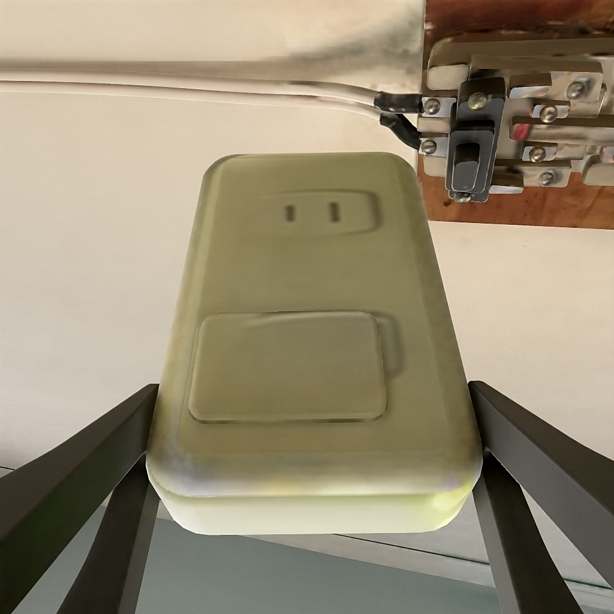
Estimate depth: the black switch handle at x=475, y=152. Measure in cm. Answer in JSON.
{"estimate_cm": 17.5}
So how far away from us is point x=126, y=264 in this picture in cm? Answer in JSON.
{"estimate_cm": 37.4}
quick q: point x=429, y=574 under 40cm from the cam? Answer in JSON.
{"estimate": false}
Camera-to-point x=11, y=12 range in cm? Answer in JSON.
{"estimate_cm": 23.6}
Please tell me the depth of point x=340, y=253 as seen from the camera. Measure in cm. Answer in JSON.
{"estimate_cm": 12.8}
